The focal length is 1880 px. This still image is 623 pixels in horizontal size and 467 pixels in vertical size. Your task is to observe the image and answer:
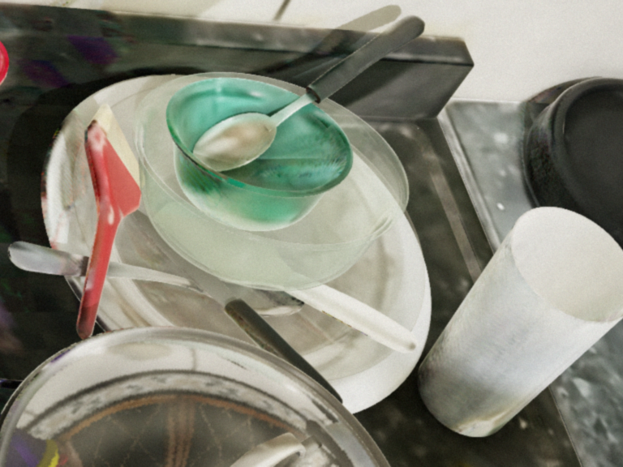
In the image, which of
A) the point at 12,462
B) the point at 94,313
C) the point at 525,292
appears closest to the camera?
the point at 12,462

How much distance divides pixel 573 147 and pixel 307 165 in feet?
0.838

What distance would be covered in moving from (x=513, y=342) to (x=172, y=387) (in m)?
0.263

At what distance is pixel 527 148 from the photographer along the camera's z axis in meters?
1.392

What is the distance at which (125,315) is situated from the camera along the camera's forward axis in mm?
1105

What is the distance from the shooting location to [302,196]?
113.0cm

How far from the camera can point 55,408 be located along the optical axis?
0.937m

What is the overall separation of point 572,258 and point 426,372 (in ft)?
0.395

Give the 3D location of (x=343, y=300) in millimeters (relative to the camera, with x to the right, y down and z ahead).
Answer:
(20, 41, 1151)

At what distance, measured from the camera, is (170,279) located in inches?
43.77

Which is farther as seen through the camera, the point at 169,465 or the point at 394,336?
the point at 394,336

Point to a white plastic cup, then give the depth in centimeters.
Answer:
(583,267), 118.4 centimeters

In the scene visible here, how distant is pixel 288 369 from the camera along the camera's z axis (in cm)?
103.1

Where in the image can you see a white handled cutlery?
(381, 333)

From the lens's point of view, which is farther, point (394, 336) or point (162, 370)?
point (394, 336)

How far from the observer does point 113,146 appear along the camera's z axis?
1.140 m

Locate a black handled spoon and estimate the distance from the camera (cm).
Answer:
(226,146), 120.4 cm

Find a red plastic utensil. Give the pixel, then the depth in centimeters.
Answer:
(122, 169), 113.7 centimeters

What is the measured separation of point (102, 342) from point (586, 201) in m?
0.469

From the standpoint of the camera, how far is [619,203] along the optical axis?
1.356 meters

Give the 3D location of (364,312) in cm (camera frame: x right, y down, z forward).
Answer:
(3.2, 4.8, 114.8)
